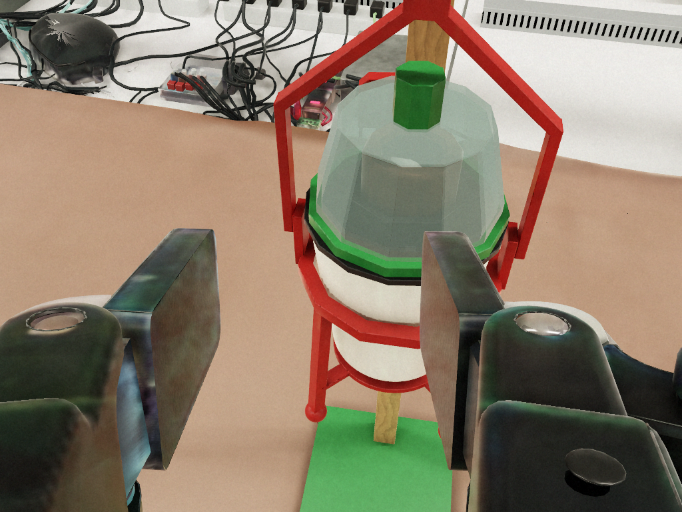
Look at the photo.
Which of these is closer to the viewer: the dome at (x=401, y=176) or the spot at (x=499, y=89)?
the dome at (x=401, y=176)
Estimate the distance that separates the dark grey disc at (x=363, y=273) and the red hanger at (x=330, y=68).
~7.1 centimetres
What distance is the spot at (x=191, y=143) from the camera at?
~94.0 centimetres
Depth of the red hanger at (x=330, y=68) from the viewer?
~20.7 centimetres
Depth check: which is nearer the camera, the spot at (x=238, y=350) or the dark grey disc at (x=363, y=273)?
the dark grey disc at (x=363, y=273)
